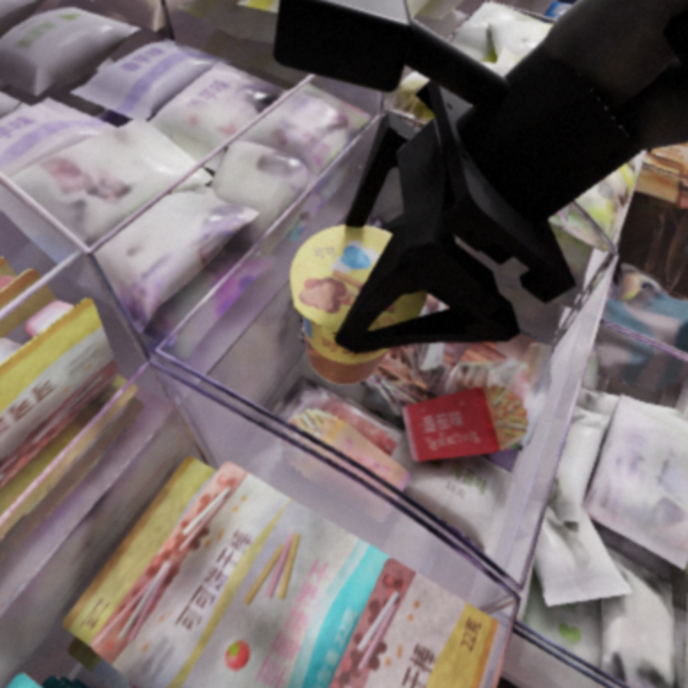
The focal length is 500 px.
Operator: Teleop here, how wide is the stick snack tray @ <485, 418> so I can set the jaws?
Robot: 5.5 cm.
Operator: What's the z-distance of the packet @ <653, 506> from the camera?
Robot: 47.3 cm.
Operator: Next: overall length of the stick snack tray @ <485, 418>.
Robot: 11.2 cm.
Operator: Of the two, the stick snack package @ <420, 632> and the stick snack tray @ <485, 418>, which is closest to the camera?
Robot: The stick snack package.
